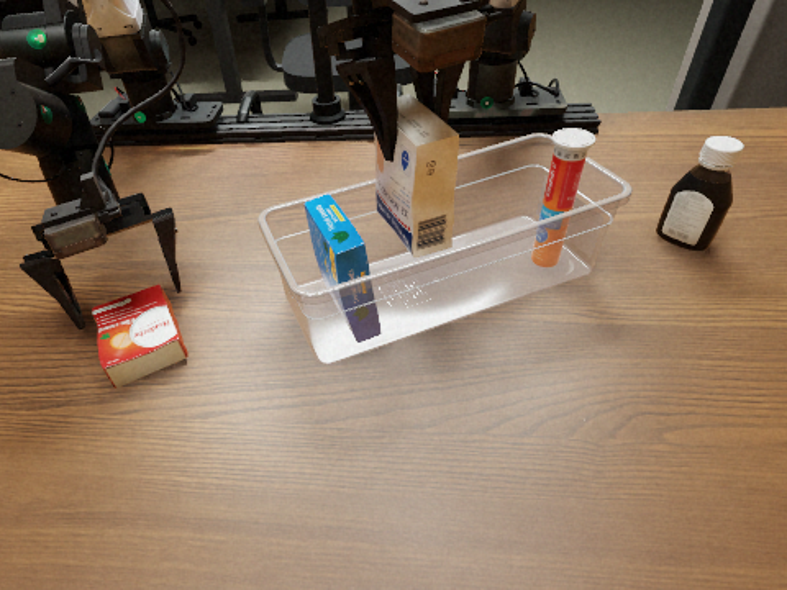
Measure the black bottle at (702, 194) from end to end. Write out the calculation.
True size ≈ 8.9 cm
Opposite edges: (681, 247), (714, 165)
Apparent size = √((714 - 681)² + (247 - 165)²) = 88 px
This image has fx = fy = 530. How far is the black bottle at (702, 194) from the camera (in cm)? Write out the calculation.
Depth = focal length · true size / apparent size = 530 · 8.9 / 88 = 53.6 cm
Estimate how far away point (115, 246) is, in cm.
63.9
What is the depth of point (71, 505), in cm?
39.8
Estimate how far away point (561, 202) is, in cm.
48.3
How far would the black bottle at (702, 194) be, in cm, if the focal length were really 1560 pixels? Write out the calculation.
Depth = focal length · true size / apparent size = 1560 · 8.9 / 88 = 157.8 cm
